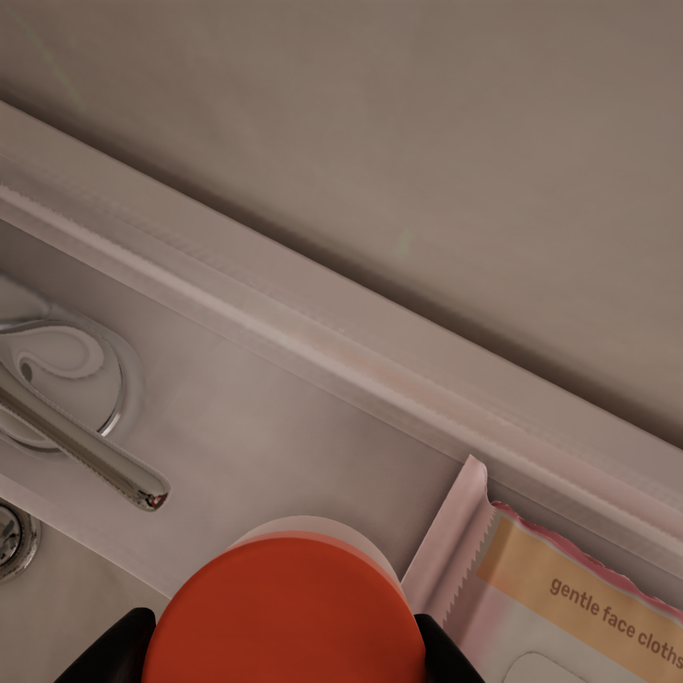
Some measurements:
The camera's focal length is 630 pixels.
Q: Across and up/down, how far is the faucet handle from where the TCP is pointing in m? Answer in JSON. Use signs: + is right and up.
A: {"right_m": -0.07, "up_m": 0.04}
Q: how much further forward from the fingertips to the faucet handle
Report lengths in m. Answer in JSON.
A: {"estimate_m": 0.06}
